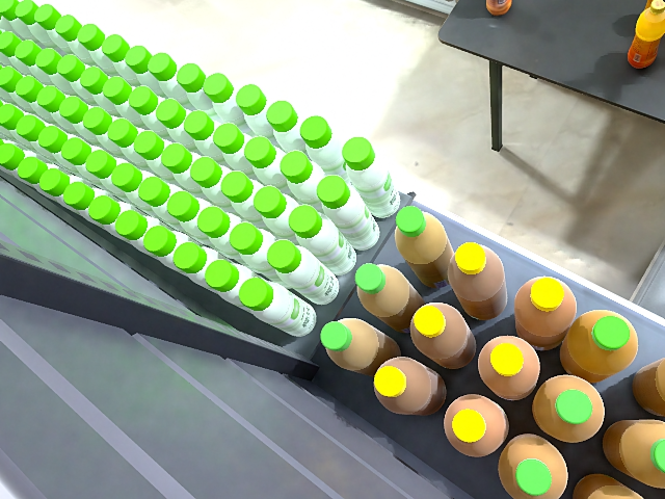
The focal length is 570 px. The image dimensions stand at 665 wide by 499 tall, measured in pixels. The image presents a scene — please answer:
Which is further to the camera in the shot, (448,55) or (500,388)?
(448,55)

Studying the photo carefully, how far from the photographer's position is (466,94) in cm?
239.8

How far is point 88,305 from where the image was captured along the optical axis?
38.2cm

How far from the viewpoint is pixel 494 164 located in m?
2.269

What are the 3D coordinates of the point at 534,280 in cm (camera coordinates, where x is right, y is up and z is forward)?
(21.0, -3.2, 59.2)

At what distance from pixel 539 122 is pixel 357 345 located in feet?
6.327

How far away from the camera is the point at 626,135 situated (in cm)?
215.1

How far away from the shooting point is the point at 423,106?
243.9cm

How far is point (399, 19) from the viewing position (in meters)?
2.611

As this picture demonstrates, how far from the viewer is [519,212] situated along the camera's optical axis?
2.182m

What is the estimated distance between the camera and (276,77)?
2715mm

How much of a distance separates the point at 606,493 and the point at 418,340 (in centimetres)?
22.2

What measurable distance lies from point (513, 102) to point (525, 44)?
0.796 metres

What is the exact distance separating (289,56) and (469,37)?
1.305m

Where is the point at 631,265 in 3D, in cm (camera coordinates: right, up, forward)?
(105.2, -5.7, 201.0)

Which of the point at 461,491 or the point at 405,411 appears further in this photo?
the point at 461,491

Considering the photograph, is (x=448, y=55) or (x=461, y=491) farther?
(x=448, y=55)
